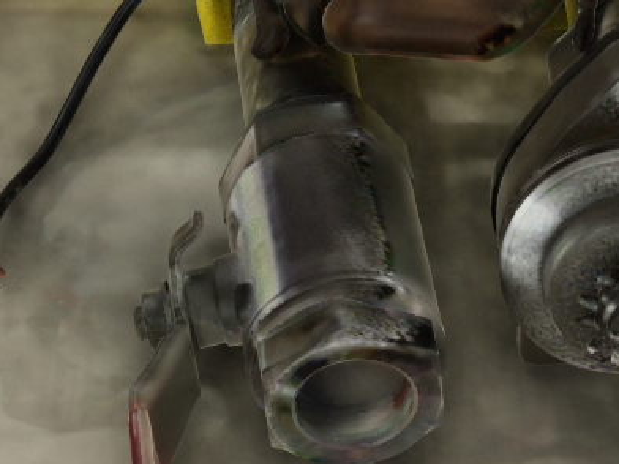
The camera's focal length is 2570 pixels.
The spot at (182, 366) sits 574 mm from the camera.
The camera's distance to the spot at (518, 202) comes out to 551 mm.
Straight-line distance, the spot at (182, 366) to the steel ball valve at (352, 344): 47 mm.
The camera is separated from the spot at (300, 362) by 548 mm.
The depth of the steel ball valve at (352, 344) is 546 mm.
